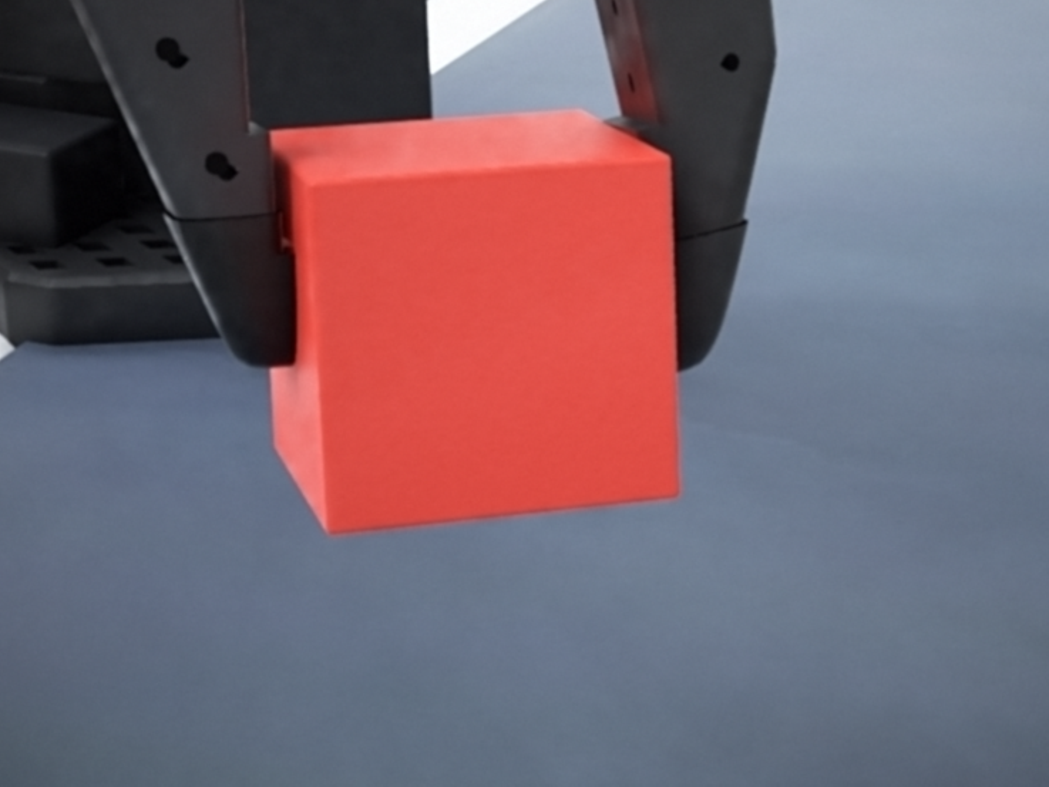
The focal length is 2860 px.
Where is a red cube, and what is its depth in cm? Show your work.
Location: (480, 242)
Endpoints: (297, 333), (674, 307)
Apparent span = √((674 − 297)² + (333 − 307)²) = 378 px
Real span ≈ 3.1 cm
Depth = focal length × real span ÷ apparent span = 2860 × 3.1 ÷ 378 = 23.5 cm
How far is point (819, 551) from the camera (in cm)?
39.9
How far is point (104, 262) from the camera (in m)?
0.477
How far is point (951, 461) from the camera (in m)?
0.426
